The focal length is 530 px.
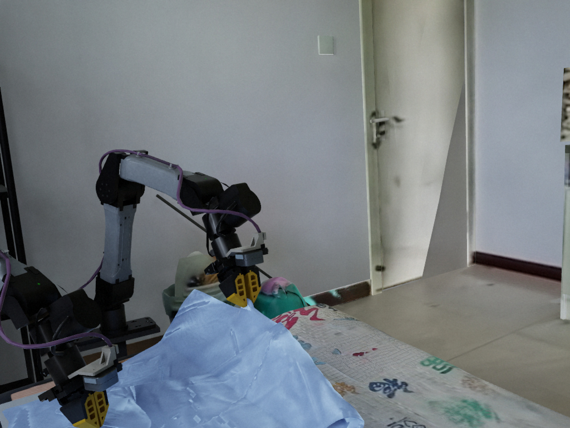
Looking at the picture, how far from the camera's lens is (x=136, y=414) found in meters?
0.933

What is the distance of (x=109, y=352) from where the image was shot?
868mm

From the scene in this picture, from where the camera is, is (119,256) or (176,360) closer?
(176,360)

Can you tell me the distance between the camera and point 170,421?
2.969ft

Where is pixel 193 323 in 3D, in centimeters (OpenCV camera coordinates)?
(-20.3, 24.2, 116.6)

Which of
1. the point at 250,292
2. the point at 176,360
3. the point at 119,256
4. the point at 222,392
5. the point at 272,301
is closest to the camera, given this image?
the point at 222,392

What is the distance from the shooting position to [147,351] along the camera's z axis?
1.198 meters

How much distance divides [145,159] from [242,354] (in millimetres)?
477

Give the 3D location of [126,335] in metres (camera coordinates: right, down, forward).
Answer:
(-0.394, 0.301, 1.306)

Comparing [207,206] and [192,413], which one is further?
[207,206]

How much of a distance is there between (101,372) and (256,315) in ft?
0.973

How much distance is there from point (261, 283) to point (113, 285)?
1079mm

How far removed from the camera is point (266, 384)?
35.80 inches

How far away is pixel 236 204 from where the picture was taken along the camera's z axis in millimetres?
1004

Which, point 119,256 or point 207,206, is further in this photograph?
point 119,256

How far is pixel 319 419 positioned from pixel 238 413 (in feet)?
0.540

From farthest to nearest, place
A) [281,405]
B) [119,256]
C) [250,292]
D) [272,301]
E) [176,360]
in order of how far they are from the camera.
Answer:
[272,301] → [119,256] → [176,360] → [250,292] → [281,405]

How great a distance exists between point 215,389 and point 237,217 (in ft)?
1.056

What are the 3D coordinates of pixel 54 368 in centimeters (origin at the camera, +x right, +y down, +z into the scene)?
(-38.3, 25.7, 87.8)

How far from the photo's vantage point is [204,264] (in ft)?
6.629

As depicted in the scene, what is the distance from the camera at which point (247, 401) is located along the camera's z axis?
91.4 cm

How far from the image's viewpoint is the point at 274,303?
2.183 metres

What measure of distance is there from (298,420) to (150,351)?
1.594 ft
